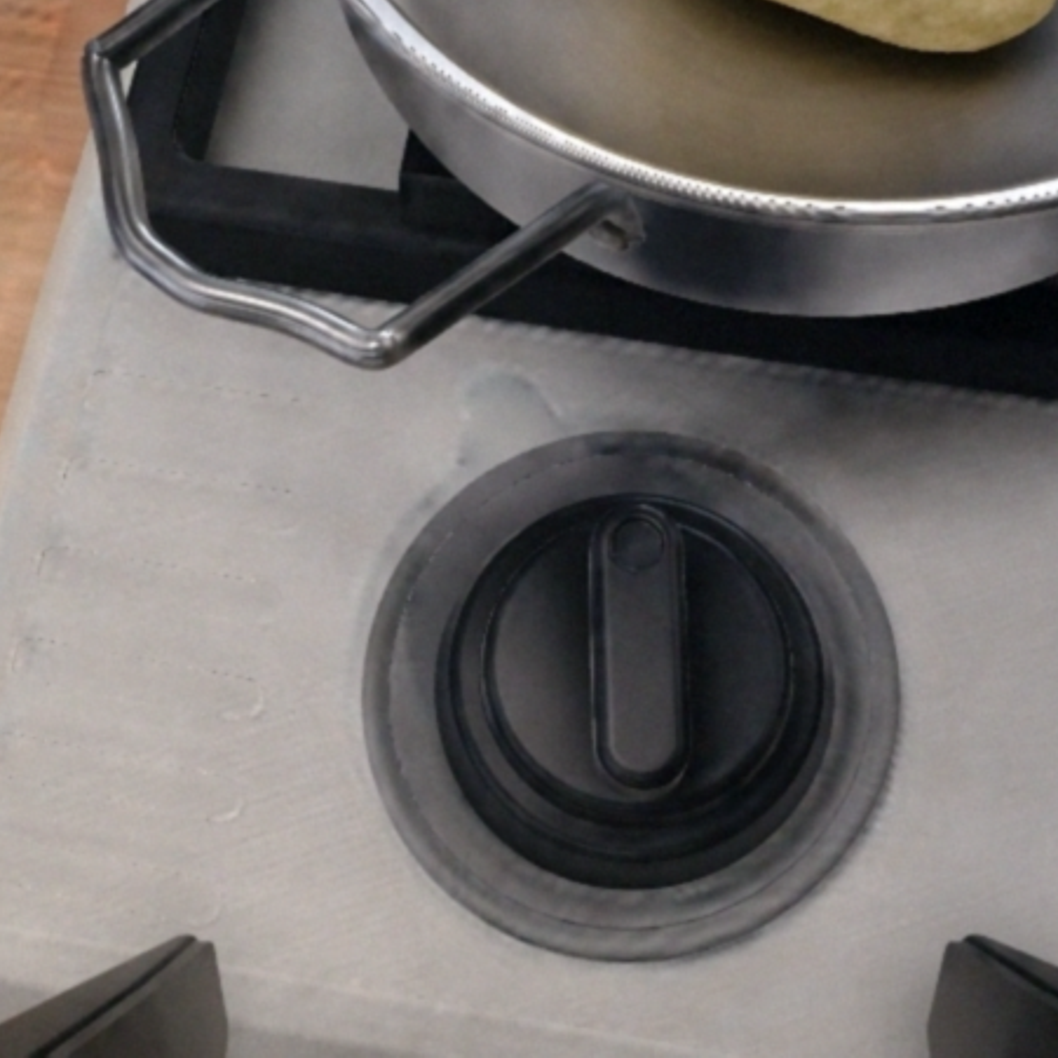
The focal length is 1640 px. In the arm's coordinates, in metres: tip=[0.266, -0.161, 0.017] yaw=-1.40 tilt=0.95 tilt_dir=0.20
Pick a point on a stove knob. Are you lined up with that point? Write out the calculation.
Stove knob: pixel (585, 639)
Spot straight below the gripper: (579, 986)
Error right in the image: about 0.001 m
Error up in the image: about 0.028 m
Image right, in the arm's axes = (cos(yaw), sin(yaw)) = (cos(-1.40), sin(-1.40)) = (0.170, -0.985)
Image up, in the arm's axes = (-sin(yaw), cos(yaw)) = (0.985, 0.170)
Move = error right * image right + error up * image up = 0.001 * (0.170, -0.985) + 0.028 * (0.985, 0.170) = (0.028, 0.004) m
Target = tip + move = (0.266, -0.161) + (0.028, 0.004) = (0.294, -0.157) m
Length of the move = sqrt(0.028^2 + 0.004^2) = 0.028 m
Lined up (within 0.02 m)? 0.028 >= 0.02, so no
